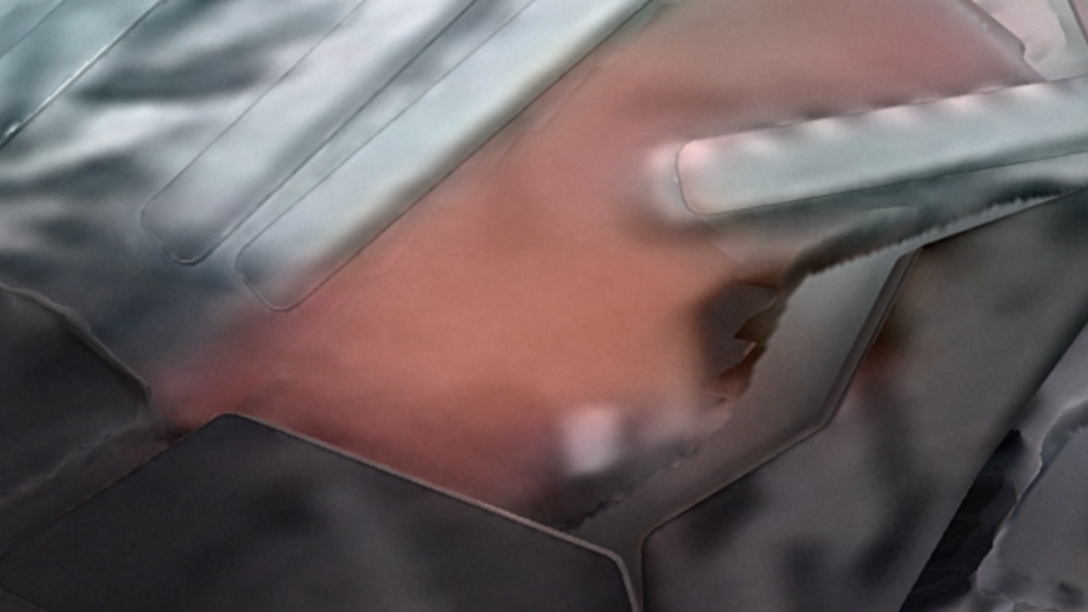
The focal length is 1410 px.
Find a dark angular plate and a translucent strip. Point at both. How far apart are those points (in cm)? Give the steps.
Dark angular plate: pixel (155, 567), depth ~ 17.3 cm
Translucent strip: pixel (324, 242), depth ~ 19.1 cm
Difference across the image ~ 4.4 cm
Depth difference = 19.1 - 17.3 = 1.8 cm
Straight-line distance = sqrt(difference across the image**2 + depth difference**2) = sqrt(4.4**2 + 1.8**2) = 4.8 cm
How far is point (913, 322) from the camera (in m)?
0.185
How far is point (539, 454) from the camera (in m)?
0.192
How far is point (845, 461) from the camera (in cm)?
18.2
